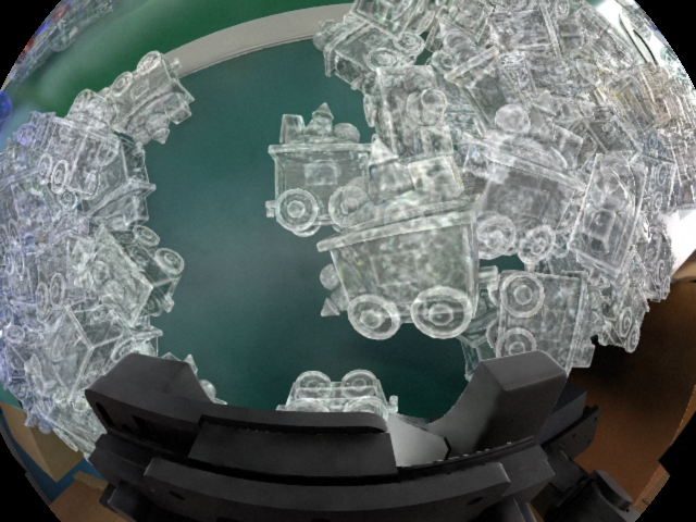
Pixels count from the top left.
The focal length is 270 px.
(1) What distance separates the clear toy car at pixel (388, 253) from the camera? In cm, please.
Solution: ~9.3 cm.
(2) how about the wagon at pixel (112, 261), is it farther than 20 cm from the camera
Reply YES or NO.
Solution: NO.
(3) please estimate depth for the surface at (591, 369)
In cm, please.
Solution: ~34.4 cm.
